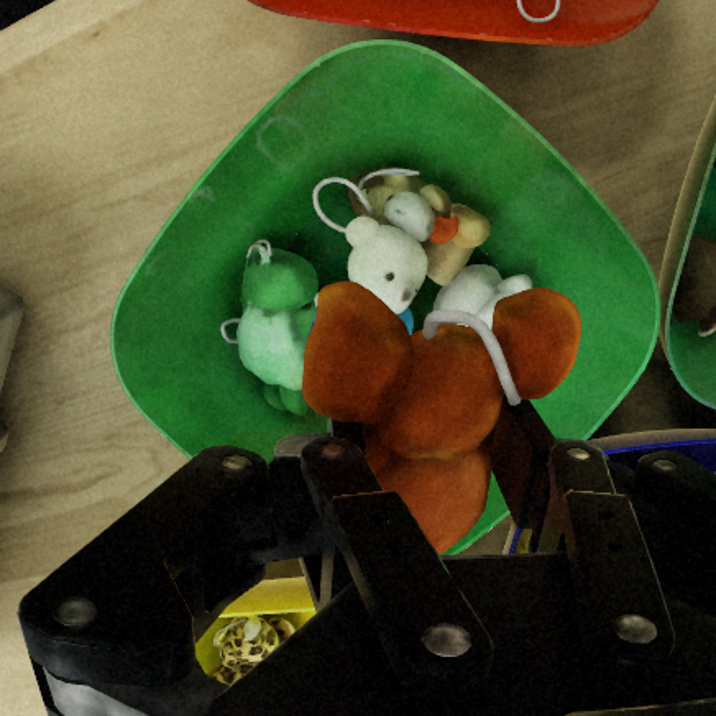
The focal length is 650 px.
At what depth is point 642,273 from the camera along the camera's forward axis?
0.259m

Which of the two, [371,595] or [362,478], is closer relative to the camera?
[371,595]

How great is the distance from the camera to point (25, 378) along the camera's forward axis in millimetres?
353

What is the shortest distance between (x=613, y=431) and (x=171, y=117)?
0.307 metres

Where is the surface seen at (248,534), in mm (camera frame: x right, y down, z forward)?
(-21, 34, 122)

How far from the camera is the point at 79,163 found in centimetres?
31.3

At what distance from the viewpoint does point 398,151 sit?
301mm

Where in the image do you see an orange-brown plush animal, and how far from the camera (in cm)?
(383, 375), 13.9 cm

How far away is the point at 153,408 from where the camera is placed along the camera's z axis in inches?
10.80

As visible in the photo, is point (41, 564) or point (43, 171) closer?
point (43, 171)

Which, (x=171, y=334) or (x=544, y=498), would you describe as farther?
(x=171, y=334)

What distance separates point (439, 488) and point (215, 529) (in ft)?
0.190

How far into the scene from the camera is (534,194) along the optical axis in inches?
10.94

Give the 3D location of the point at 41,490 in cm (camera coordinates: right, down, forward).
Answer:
(-19.9, 8.9, 37.8)

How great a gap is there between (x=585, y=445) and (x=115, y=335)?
0.644ft

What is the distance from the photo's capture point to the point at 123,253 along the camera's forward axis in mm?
330

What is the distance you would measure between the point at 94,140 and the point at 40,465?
0.202 meters

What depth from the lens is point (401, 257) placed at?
28.3 centimetres
